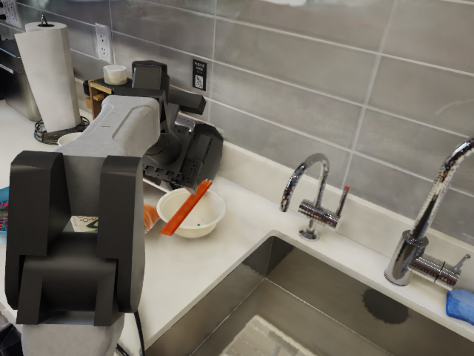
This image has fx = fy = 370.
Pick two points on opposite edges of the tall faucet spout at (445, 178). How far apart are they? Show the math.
True span ≈ 21.7 cm
Opposite edges: (411, 237), (471, 135)
Span in the image = √((471 − 411)² + (237 − 135)²) = 118 px
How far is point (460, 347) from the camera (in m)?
0.704
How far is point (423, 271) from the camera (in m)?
0.706
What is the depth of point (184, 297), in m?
0.682
